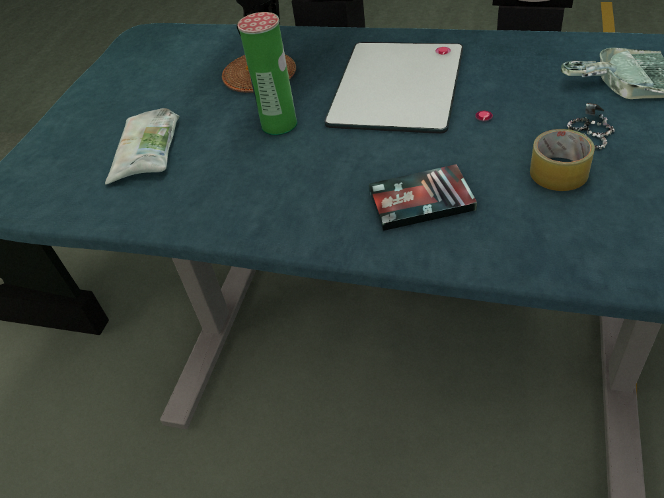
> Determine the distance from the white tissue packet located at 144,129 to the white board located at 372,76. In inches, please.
17.9 inches
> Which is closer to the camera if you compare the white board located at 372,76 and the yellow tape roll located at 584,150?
the yellow tape roll
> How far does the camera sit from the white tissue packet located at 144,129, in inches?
46.3 inches
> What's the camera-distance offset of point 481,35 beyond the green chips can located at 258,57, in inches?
11.0 inches
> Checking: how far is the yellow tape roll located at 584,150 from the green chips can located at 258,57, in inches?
21.6 inches
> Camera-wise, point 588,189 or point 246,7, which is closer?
point 588,189
